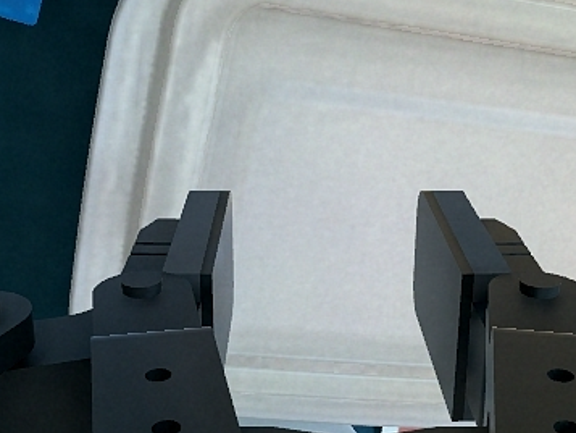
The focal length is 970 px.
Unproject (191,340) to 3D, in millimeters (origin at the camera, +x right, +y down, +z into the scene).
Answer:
(-9, 12, 95)

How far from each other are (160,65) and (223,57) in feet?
0.048

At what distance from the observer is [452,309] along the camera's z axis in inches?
5.20

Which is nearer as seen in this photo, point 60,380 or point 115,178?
point 60,380

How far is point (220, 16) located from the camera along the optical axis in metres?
0.218

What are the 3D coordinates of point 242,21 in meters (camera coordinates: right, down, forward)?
(-0.010, -0.045, 0.223)

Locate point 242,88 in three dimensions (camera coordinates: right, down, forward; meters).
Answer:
(-0.011, -0.030, 0.229)

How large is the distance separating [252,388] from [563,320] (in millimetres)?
156

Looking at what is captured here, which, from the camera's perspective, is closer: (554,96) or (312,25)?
(312,25)

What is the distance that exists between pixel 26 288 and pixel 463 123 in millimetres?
141

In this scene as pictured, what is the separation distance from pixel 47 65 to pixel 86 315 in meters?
0.164

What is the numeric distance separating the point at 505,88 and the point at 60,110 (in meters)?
0.124

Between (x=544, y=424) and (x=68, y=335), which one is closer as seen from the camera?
(x=544, y=424)

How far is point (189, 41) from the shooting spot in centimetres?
21.9

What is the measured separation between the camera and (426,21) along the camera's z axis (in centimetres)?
22.9

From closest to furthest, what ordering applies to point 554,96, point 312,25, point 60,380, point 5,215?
point 60,380
point 312,25
point 554,96
point 5,215

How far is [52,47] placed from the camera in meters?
0.270

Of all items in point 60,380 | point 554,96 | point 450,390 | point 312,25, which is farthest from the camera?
point 554,96

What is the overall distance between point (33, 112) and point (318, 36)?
93 mm

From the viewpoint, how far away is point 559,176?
256 mm

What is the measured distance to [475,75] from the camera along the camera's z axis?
0.791 ft

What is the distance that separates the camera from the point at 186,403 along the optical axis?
0.084 meters

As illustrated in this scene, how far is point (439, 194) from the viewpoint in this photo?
0.509ft
